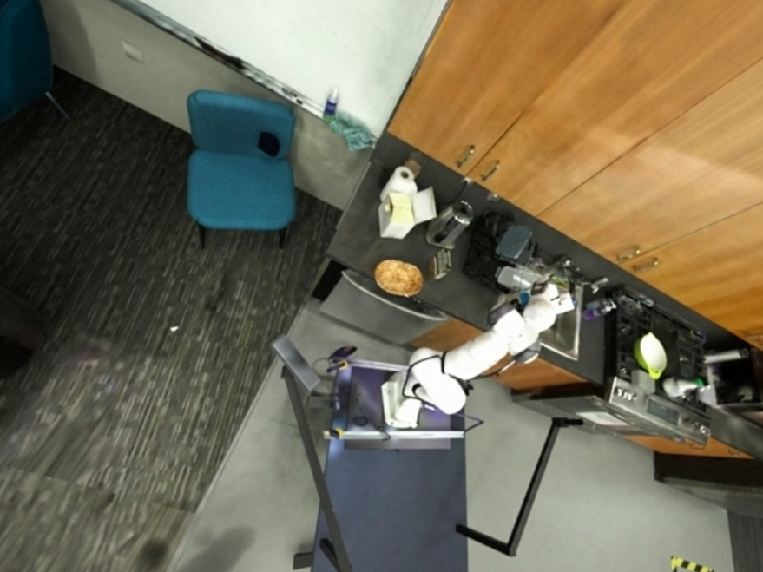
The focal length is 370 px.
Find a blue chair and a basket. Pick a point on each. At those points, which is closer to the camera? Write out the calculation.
Blue chair: pixel (242, 193), depth ≈ 197.6 cm
Basket: pixel (409, 289), depth ≈ 170.4 cm
Compare the depths: 170.4 < 197.6
Closer: basket
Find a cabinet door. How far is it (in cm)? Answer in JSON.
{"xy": [694, 38], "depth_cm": 87.1}
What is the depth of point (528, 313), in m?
1.289
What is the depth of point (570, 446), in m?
2.801
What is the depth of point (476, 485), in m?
2.383
